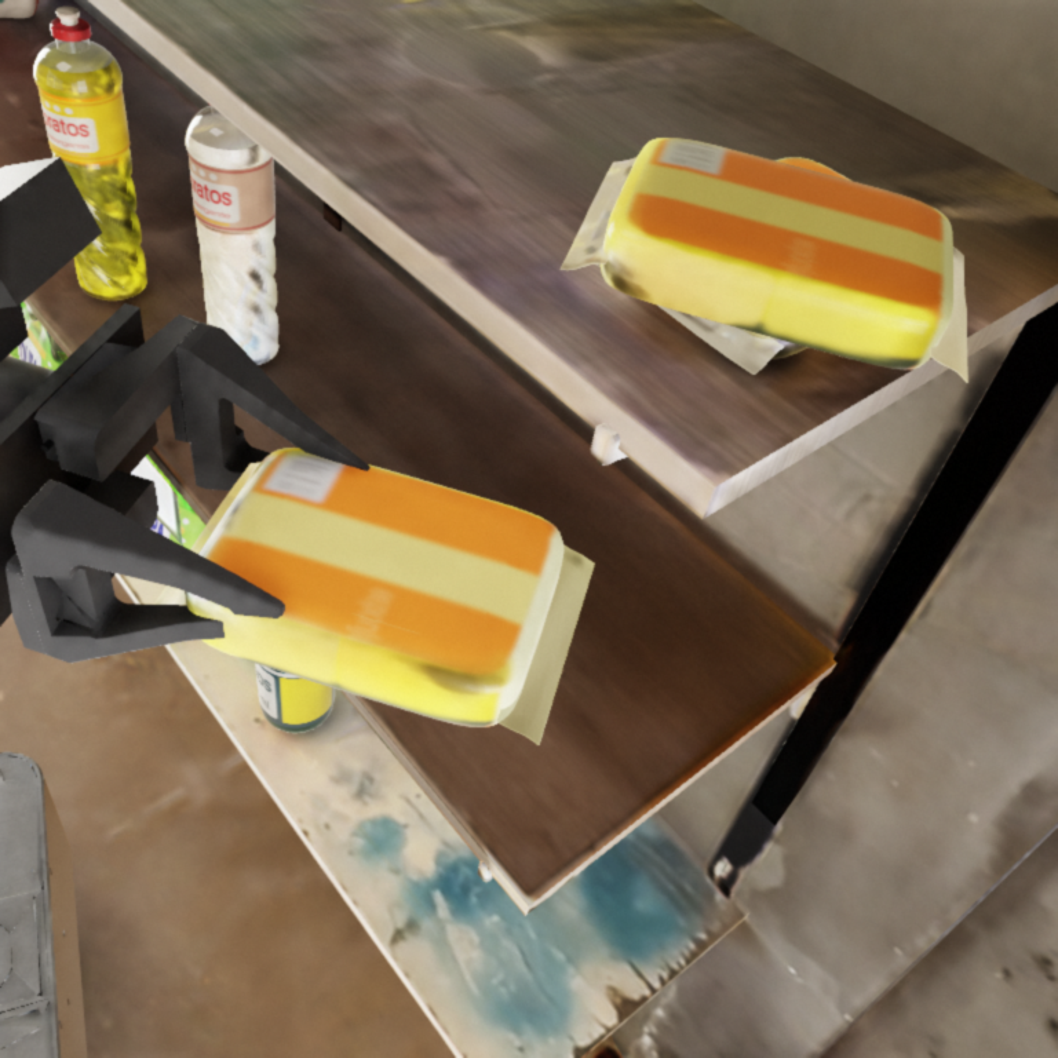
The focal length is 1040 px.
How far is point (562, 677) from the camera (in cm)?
71.3
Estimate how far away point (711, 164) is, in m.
0.38
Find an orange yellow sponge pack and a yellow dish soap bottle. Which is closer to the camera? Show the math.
Orange yellow sponge pack: pixel (437, 606), depth ≈ 33.4 cm
Yellow dish soap bottle: pixel (65, 95), depth ≈ 79.0 cm
Compare the depths: 33.4 < 79.0
Answer: orange yellow sponge pack
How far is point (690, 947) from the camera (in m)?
0.94
